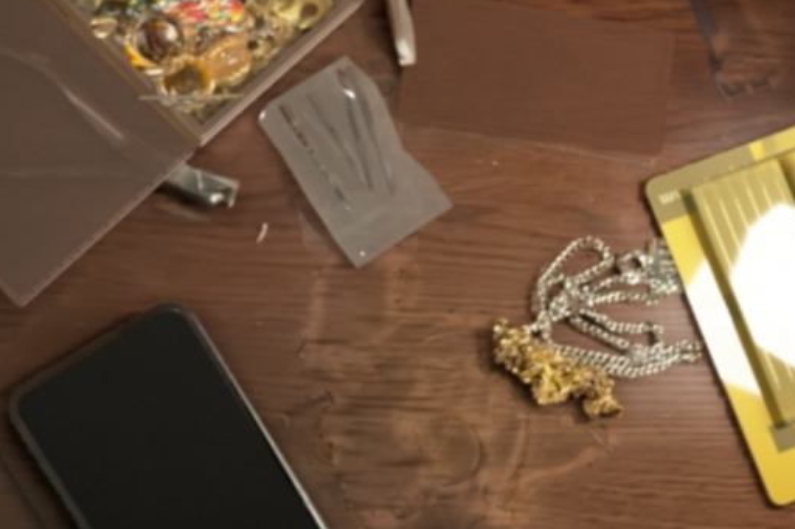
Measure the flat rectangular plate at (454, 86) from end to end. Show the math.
Actual span ≈ 10.5 cm
Edges: (416, 53), (668, 89)
Span in the image = sqrt((668 - 416)^2 + (89 - 53)^2) = 255 px
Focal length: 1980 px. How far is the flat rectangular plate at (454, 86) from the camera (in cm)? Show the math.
Distance = focal length * actual span / span in the image = 1980 * 10.5 / 255 = 81.5 cm
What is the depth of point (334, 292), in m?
0.777
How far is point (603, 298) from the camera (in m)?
0.785
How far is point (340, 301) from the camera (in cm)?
77.7
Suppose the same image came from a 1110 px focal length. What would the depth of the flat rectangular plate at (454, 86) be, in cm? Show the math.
Distance = focal length * actual span / span in the image = 1110 * 10.5 / 255 = 45.7 cm
